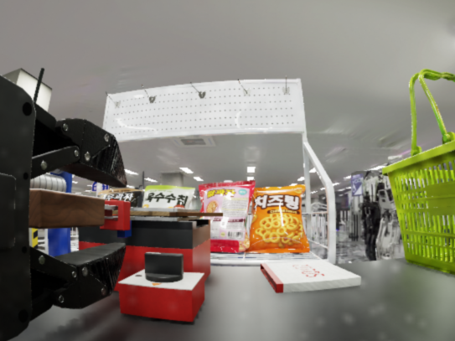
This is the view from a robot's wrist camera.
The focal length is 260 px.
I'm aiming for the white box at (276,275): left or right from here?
right
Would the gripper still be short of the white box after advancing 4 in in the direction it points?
yes
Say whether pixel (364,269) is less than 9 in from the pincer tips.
no
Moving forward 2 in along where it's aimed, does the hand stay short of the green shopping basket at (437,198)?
yes
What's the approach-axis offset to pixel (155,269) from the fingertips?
around 2.0 in
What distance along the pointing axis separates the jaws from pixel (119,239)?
around 3.5 in
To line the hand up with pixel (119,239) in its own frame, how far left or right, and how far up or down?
left 1.9 in, down 1.1 in
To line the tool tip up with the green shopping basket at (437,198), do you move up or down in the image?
up
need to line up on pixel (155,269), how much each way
right 0.4 in, down 2.1 in
